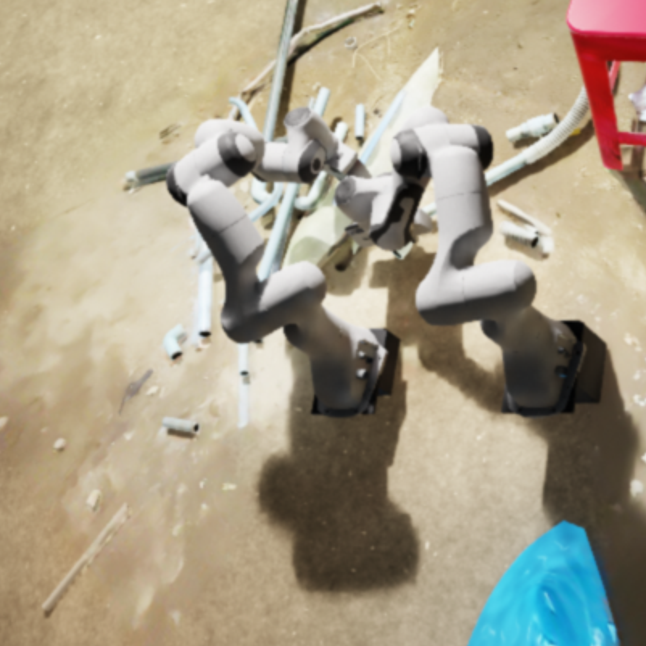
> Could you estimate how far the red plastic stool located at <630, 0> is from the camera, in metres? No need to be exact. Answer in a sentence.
It's roughly 3.3 metres from the lens.
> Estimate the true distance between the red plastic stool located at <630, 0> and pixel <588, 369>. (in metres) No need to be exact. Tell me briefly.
About 0.8 metres.
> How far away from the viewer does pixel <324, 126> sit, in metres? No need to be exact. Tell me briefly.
Close to 3.9 metres.
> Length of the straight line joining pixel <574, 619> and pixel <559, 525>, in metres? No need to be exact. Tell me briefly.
About 0.2 metres apart.
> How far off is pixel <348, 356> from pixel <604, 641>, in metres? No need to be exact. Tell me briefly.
Close to 0.8 metres.
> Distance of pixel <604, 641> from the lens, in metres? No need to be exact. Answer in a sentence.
It's 3.3 metres away.
